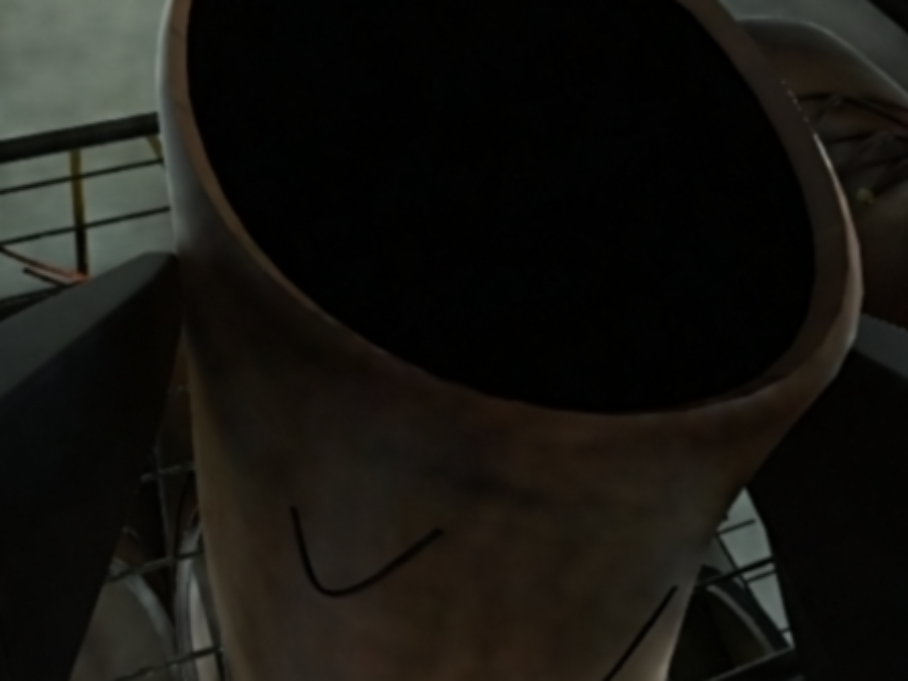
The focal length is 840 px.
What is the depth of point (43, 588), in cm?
7.4
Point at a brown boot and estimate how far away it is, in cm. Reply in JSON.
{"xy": [416, 284], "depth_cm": 26.4}
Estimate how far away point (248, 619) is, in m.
0.113
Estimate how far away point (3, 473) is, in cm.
6.6
